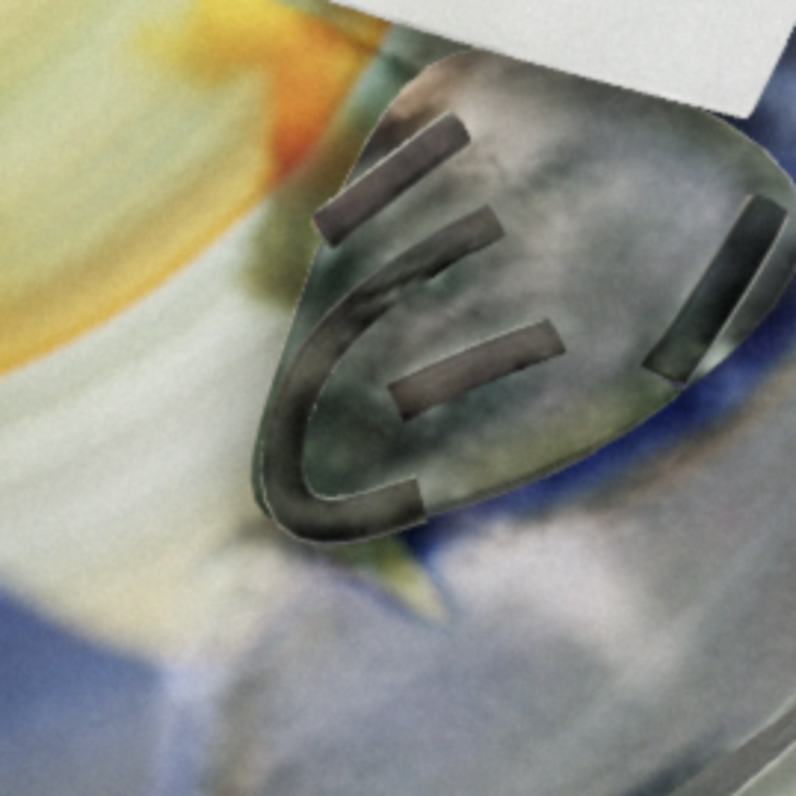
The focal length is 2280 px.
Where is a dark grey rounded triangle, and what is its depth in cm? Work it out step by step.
Position in the image: (537, 241)
Edge pixels: (308, 271), (701, 377)
Apparent size = √((701 − 308)² + (377 − 271)²) = 407 px
Real size ≈ 3.5 cm
Distance = focal length × real size / apparent size = 2280 × 3.5 / 407 = 19.6 cm
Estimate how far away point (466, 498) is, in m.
0.193
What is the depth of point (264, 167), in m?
0.208
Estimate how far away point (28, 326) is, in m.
0.205
